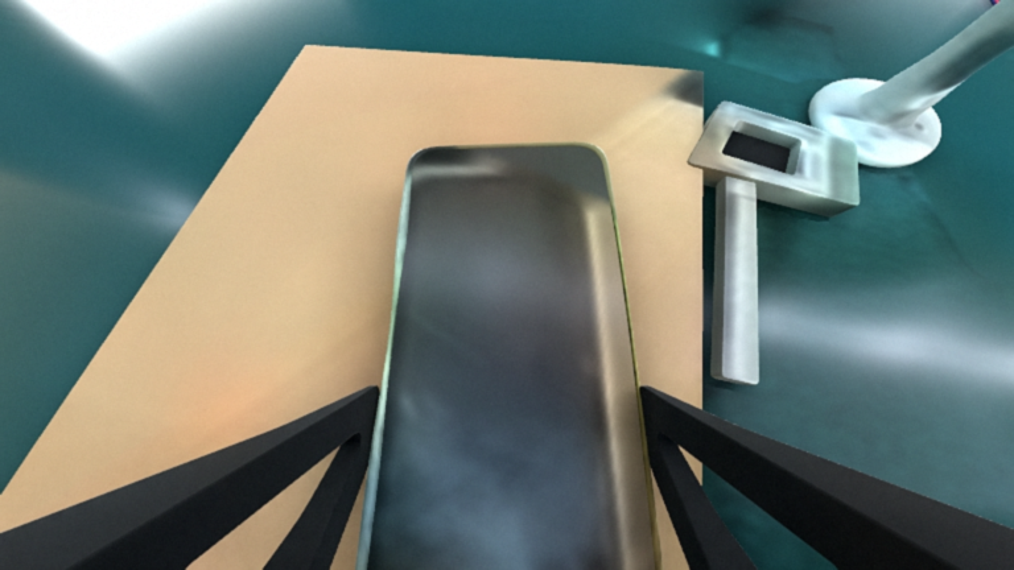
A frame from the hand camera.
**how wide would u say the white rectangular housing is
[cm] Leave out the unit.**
4.9

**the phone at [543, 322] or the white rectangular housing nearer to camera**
phone

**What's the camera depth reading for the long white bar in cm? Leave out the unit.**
12.9

